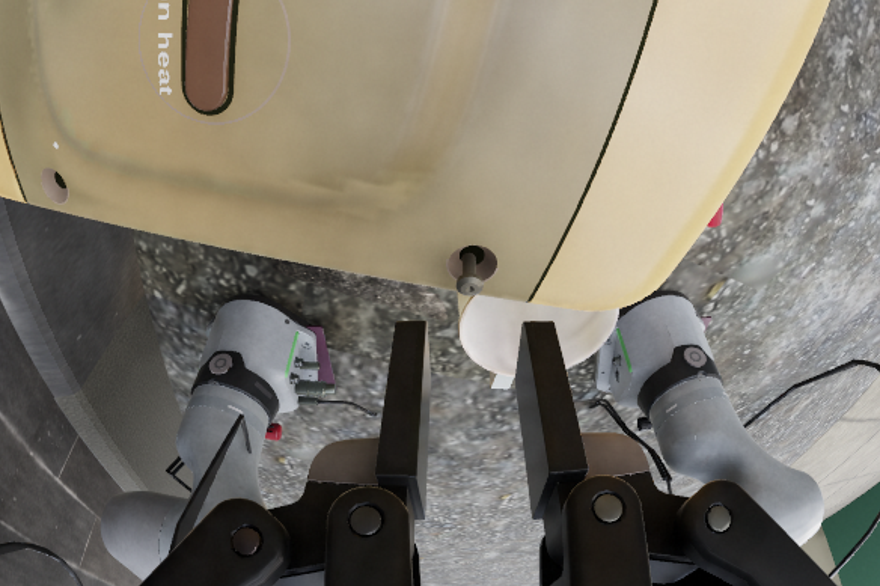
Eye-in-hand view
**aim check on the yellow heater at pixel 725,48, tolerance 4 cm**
no

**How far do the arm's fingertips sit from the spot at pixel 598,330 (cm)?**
approximately 29.5 cm

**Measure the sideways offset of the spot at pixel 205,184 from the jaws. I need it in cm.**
left 6.9 cm

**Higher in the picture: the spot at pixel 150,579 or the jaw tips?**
the jaw tips

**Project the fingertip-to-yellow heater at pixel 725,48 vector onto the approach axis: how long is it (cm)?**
approximately 2.8 cm

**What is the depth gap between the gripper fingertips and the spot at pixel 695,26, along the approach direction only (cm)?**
approximately 2.7 cm

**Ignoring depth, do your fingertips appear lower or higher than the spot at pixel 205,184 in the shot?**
lower

